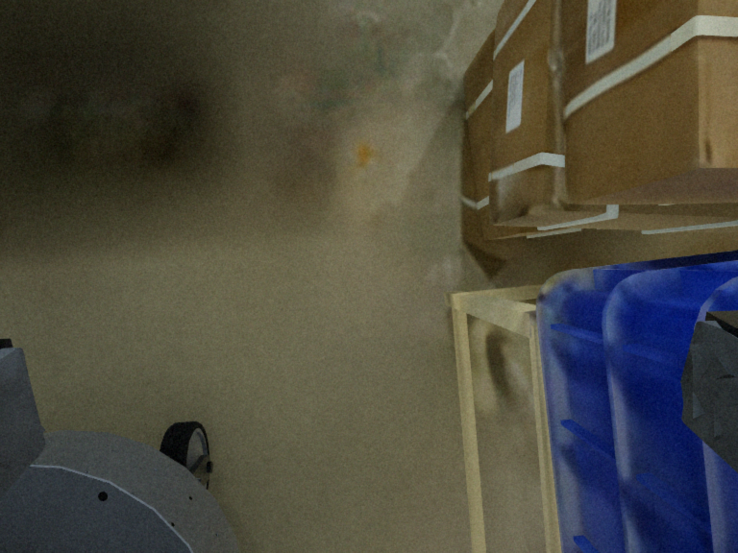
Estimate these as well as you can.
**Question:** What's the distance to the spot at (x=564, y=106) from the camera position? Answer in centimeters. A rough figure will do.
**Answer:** 60 centimeters

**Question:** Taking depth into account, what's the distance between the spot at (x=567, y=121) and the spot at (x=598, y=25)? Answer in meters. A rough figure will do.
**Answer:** 0.11 meters

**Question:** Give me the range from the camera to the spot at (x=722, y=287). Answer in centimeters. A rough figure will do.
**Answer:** 27 centimeters

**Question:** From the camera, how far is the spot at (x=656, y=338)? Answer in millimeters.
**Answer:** 341 millimeters

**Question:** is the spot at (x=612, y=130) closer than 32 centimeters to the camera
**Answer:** No

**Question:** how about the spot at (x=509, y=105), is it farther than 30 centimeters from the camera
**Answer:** Yes

